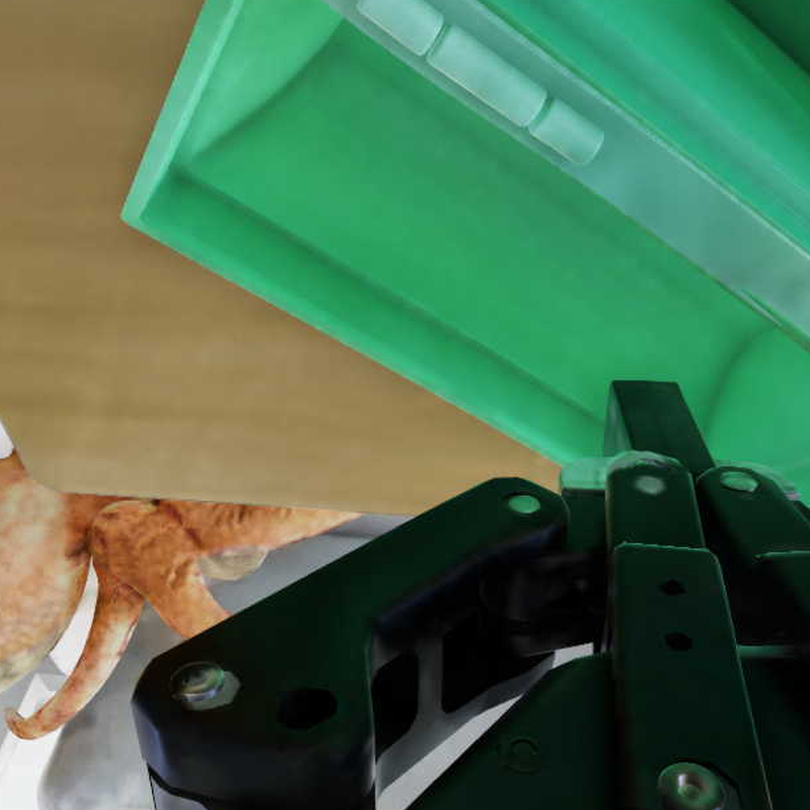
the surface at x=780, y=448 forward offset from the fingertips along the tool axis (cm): 1.7
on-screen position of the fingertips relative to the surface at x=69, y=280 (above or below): below
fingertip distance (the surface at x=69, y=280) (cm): 13.6
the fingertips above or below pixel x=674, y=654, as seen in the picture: above
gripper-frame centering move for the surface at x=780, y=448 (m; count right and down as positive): (0.033, 0.013)
